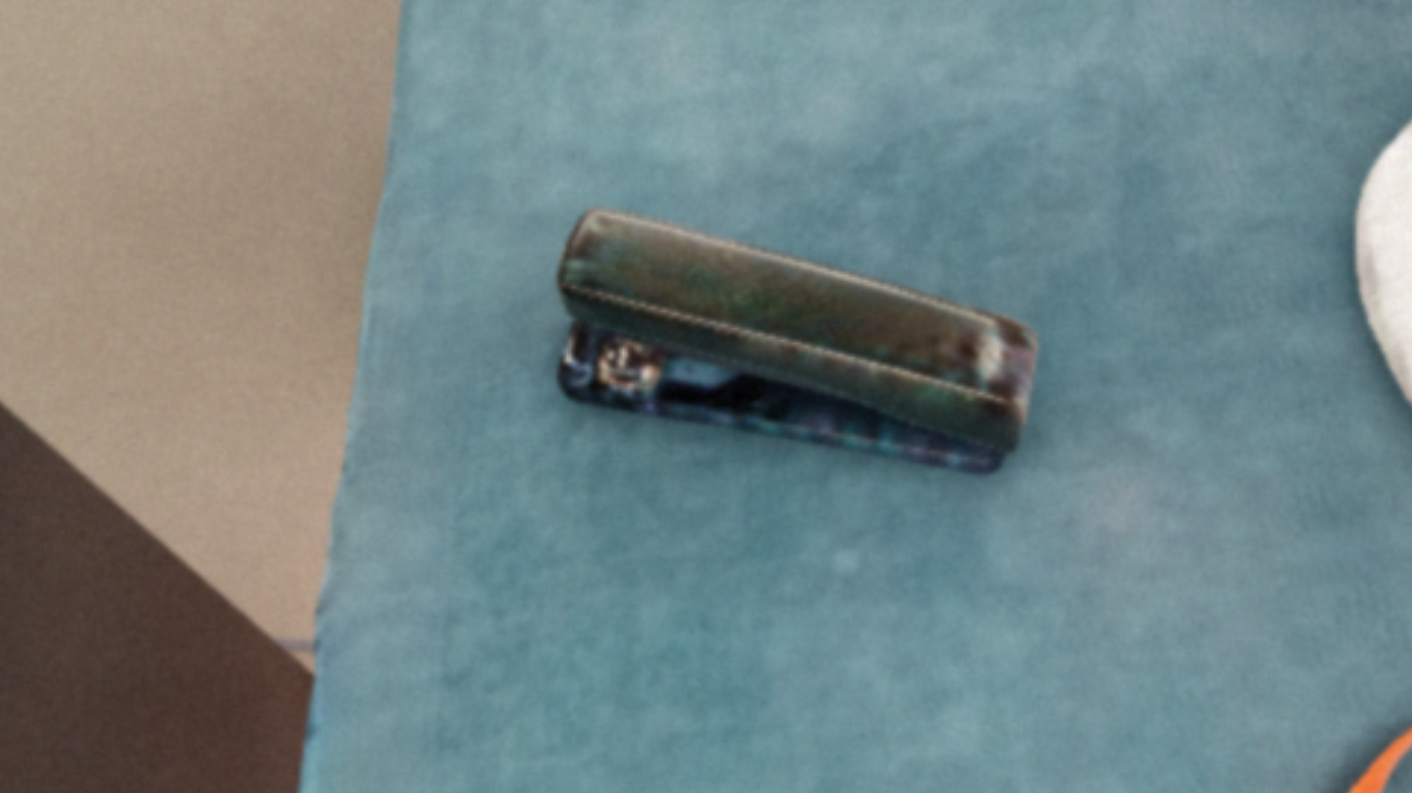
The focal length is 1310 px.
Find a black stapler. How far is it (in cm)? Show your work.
Location: (959, 411)
Endpoints: (560, 299), (1031, 385)
Apparent size = √((1031 - 560)² + (385 - 299)²) = 479 px
Real size ≈ 11.4 cm
Distance from the camera = focal length × real size / apparent size = 1310 × 11.4 / 479 = 31.2 cm
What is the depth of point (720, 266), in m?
0.314
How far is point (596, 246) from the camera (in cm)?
31.4
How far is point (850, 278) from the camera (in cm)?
31.7
